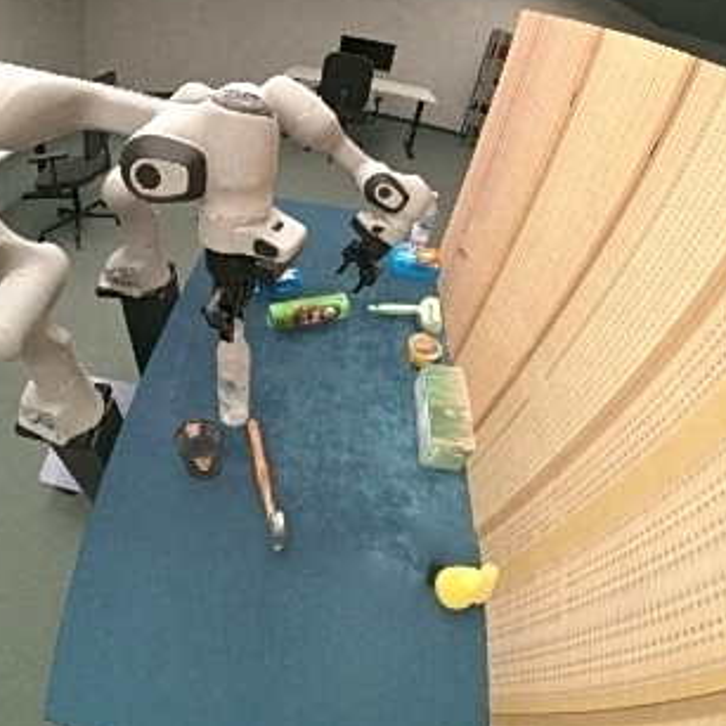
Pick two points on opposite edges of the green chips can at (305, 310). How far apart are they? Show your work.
True size: about 21.3 cm
Edge pixels: (267, 317), (345, 304)
Apparent size = sqrt((345 - 267)^2 + (317 - 304)^2) = 79 px
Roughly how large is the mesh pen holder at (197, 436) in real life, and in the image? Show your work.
True size: about 12.2 cm
Edge pixels: (198, 418), (198, 479)
Apparent size = 479 - 418 = 61 px
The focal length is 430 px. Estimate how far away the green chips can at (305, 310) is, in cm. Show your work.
Distance = focal length * true size / apparent size = 430 * 21.3 / 79 = 115.9 cm
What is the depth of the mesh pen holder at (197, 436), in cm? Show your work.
Distance = focal length * true size / apparent size = 430 * 12.2 / 61 = 86.0 cm
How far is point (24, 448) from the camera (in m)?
1.499
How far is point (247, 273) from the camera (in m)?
0.514
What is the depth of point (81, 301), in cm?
207.5
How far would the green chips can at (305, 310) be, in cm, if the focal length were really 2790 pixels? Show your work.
Distance = focal length * true size / apparent size = 2790 * 21.3 / 79 = 752.2 cm
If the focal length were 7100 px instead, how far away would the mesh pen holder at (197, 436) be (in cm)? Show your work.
Distance = focal length * true size / apparent size = 7100 * 12.2 / 61 = 1420.0 cm
